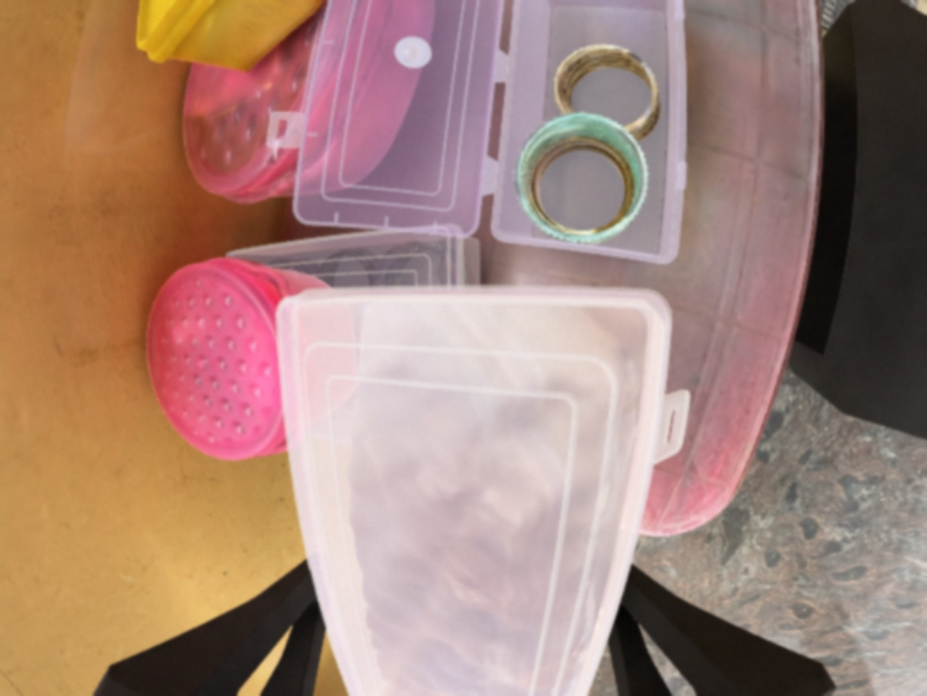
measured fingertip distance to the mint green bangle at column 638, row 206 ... 17.2 cm
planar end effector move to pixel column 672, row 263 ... Right 13.6 cm, then up 7.6 cm
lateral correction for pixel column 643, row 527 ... Right
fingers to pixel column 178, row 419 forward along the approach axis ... 13.5 cm
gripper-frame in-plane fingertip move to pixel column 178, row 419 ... Left 20.6 cm, then down 2.7 cm
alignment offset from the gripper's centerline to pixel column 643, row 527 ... Right 13.8 cm, then down 11.7 cm
